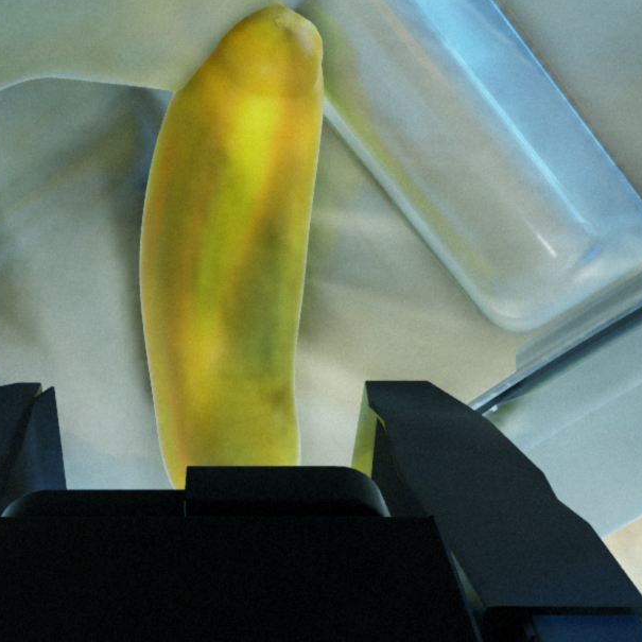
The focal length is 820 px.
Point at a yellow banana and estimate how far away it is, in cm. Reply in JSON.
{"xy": [239, 156], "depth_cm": 11.9}
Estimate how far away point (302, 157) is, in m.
0.12
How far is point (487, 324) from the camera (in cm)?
15.1
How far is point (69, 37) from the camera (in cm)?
8.6
